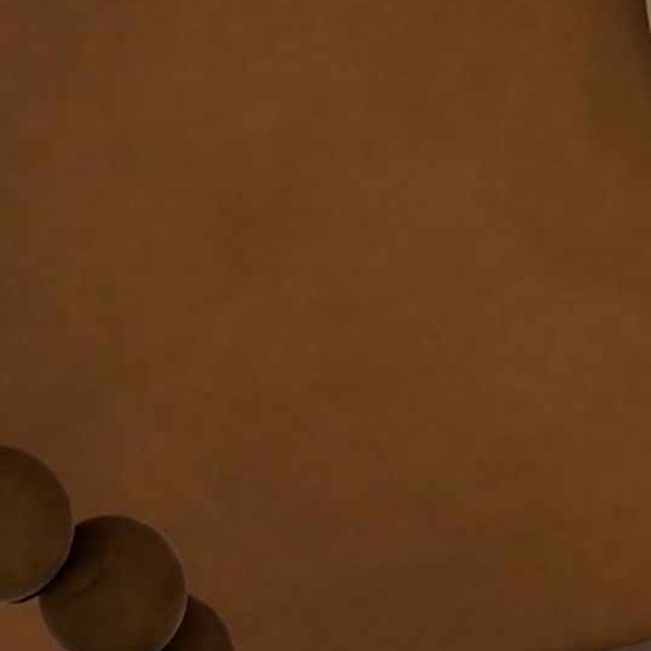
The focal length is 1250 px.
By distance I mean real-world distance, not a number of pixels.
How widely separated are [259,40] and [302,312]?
40mm

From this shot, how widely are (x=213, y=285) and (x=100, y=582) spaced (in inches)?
2.74

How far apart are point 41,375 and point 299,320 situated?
3.6cm

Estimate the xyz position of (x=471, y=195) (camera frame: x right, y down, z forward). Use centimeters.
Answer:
(1.8, -1.6, 15.3)

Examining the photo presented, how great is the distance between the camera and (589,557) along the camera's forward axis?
205mm

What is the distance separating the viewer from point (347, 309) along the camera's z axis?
16.4 centimetres

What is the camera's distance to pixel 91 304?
0.16 meters

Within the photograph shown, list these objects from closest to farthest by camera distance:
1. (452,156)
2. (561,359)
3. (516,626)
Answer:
(452,156)
(561,359)
(516,626)

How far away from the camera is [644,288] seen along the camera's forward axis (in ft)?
0.55

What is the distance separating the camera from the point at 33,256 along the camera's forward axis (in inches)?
6.03

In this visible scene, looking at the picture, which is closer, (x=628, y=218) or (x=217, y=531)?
(x=628, y=218)

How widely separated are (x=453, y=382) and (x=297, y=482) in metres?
0.03

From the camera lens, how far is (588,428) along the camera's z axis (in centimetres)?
18.4

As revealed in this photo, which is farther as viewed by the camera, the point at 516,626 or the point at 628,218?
the point at 516,626

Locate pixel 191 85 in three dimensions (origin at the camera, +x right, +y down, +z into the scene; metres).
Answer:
(-0.015, -0.027, 0.139)

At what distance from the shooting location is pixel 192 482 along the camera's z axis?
0.605ft

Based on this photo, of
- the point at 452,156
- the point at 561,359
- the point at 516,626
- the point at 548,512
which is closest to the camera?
the point at 452,156

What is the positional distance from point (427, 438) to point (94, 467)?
49mm

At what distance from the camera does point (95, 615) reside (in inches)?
3.70

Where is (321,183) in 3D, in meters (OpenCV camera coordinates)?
(0.000, -0.017, 0.150)

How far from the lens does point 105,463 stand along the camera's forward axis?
0.590ft
